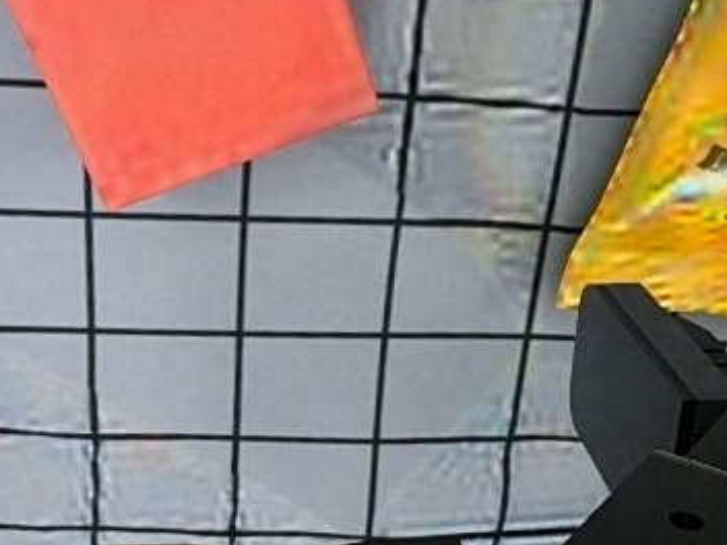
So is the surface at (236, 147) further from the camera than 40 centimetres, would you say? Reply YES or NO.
NO
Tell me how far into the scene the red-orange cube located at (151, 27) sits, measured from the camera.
I'd estimate 23.0 centimetres.
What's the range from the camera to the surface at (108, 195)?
Close to 24.2 centimetres.
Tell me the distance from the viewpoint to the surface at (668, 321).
It's 13.2 centimetres away.
